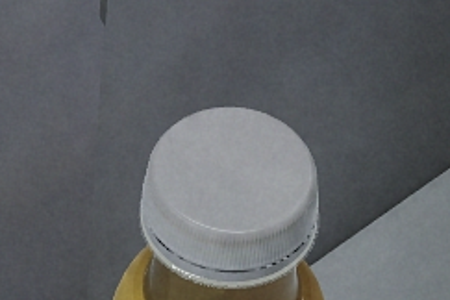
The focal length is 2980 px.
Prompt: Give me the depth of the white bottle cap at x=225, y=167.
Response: 26 inches

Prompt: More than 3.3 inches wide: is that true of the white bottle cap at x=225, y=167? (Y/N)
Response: N

